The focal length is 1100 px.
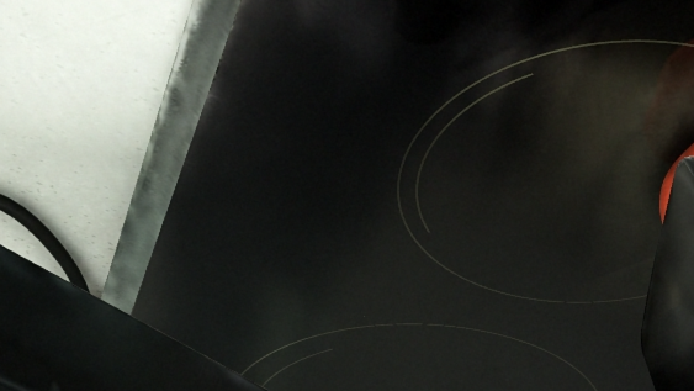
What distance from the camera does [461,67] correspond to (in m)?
0.347

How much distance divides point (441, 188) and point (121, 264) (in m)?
0.134

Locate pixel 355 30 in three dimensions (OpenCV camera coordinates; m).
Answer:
(0.003, -0.050, 0.336)

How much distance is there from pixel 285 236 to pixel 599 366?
160mm

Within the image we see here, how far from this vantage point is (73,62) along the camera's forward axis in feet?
1.167

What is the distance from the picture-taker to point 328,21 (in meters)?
0.333

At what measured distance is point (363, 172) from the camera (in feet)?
1.271

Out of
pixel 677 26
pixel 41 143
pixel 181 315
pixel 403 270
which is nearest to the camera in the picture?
pixel 677 26

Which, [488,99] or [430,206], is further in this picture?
[430,206]

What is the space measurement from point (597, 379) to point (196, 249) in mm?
191

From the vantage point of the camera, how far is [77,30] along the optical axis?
345 millimetres

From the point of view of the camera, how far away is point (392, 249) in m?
0.423

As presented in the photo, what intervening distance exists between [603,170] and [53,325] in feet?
0.795

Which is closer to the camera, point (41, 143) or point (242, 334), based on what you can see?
point (41, 143)

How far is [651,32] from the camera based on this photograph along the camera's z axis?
13.14 inches

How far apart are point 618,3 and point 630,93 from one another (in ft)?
0.127

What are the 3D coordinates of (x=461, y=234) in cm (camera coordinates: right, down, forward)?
(4.3, 1.5, 41.4)

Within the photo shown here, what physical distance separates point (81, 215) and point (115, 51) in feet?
0.298

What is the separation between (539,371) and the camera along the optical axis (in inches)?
19.28

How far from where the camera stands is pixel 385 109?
1.189ft

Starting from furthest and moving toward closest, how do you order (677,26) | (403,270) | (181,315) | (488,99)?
(181,315) → (403,270) → (488,99) → (677,26)

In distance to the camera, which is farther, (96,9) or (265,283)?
(265,283)

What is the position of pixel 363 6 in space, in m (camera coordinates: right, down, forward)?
(0.005, -0.056, 0.328)
